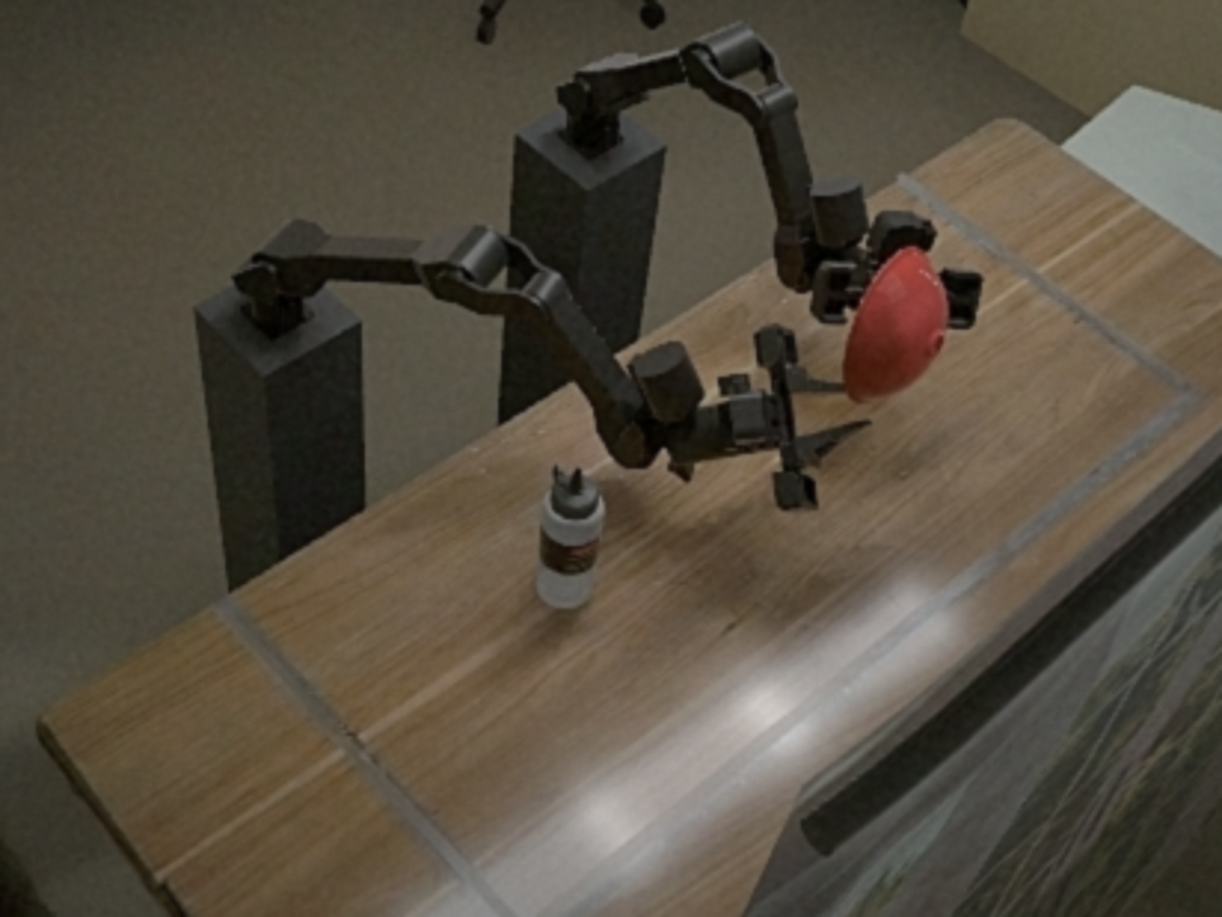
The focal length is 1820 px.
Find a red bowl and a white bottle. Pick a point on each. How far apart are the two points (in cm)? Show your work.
Red bowl: pixel (906, 319), depth ≈ 173.4 cm
White bottle: pixel (582, 517), depth ≈ 176.4 cm
Difference in the image plane ≈ 36.2 cm
Depth difference = 176.4 − 173.4 = 3.0 cm
Distance = √(difference in the image plane² + depth difference²) = √(36.2² + 3.0²) = 36.3 cm
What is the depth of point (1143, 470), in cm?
203.2
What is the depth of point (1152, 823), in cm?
188.0
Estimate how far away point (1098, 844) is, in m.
1.744
